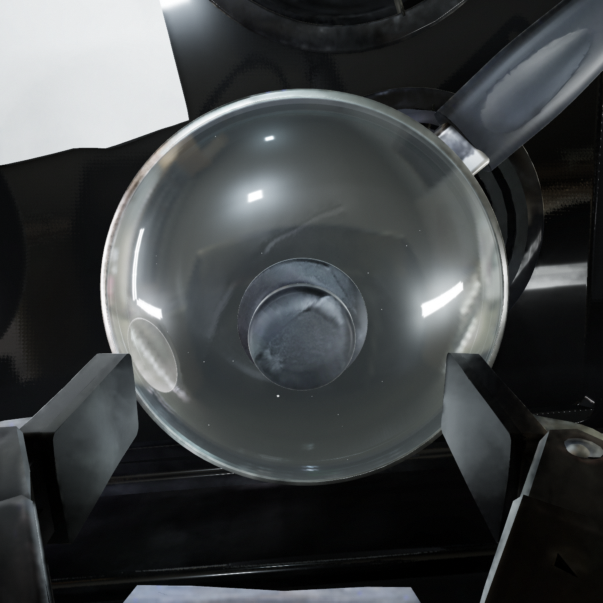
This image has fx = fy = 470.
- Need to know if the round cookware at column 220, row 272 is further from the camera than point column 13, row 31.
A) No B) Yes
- A
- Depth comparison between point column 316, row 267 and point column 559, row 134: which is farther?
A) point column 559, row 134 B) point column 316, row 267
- A
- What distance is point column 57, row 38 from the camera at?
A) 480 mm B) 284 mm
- B
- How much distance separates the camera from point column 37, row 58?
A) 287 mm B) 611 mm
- A
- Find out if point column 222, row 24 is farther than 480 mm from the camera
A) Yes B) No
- B
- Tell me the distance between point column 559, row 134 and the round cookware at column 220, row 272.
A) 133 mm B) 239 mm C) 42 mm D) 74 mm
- B
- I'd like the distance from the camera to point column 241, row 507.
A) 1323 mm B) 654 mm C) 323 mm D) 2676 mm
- C
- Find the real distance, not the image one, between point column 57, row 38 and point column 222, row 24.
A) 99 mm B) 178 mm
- A
